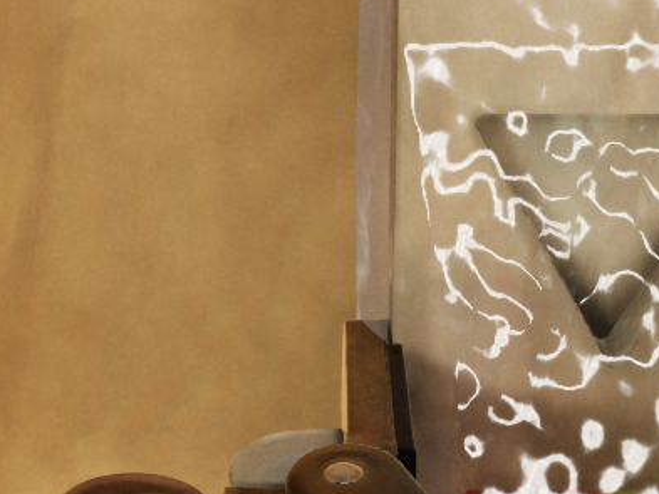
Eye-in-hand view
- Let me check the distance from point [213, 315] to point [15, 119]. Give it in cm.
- About 4.4 cm, straight-line.
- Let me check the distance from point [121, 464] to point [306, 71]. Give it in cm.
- About 7.5 cm, straight-line.
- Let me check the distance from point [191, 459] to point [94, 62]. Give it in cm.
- About 7.0 cm, straight-line.
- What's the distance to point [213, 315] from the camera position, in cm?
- That's 21.0 cm.
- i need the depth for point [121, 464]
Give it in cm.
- About 21.9 cm from the camera.
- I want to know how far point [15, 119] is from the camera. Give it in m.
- It's roughly 0.197 m from the lens.
